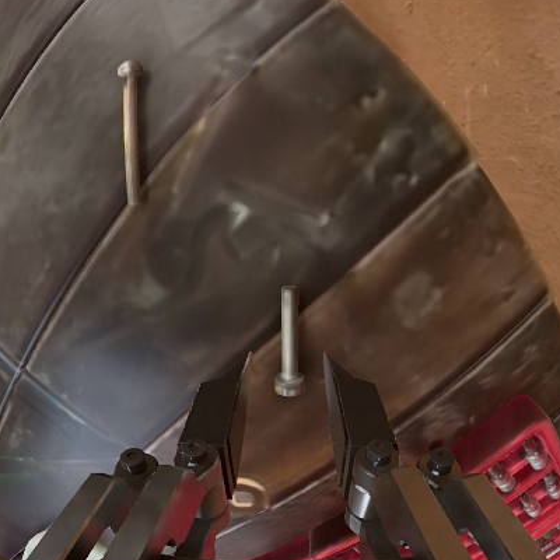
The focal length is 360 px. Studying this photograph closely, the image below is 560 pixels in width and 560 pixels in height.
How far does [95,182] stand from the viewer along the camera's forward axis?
0.401 feet

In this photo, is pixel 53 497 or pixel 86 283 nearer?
pixel 86 283

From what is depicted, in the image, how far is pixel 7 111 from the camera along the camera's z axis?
0.11 m

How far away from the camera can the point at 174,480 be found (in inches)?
2.05

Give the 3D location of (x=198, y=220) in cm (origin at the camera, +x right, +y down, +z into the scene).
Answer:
(-3.0, -2.2, 12.7)

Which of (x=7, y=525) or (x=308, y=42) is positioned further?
(x=7, y=525)

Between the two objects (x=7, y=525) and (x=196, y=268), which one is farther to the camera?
(x=7, y=525)

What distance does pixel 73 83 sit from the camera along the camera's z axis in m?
0.11

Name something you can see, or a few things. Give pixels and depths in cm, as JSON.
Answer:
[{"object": "silver bolt", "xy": [293, 382], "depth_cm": 13.5}, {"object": "long metal bolt", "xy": [130, 105], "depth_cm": 10.9}]

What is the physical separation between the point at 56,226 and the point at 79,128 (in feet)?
0.14

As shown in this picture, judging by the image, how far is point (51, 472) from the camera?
17.7cm

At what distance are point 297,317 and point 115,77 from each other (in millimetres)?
116

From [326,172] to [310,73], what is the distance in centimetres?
3.7

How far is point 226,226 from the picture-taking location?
0.417ft

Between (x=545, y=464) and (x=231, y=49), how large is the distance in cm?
25.0

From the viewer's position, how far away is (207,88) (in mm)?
112

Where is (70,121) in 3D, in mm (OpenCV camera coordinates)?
(-83, -64, 115)

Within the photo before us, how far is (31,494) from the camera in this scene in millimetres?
189
